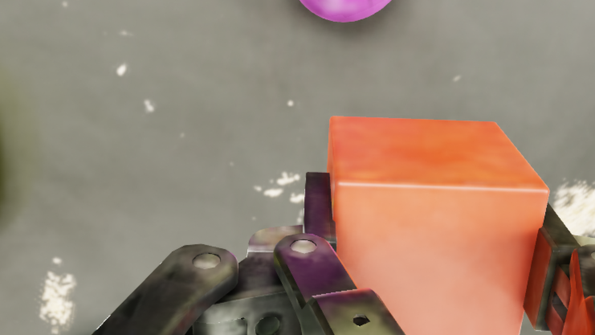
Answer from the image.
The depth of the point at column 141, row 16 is 23 cm.
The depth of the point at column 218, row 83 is 24 cm.
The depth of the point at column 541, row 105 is 24 cm.
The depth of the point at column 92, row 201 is 26 cm.
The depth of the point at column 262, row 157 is 25 cm.
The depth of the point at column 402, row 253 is 14 cm.
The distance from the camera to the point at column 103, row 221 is 26 cm.
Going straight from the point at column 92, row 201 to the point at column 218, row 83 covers 7 cm.
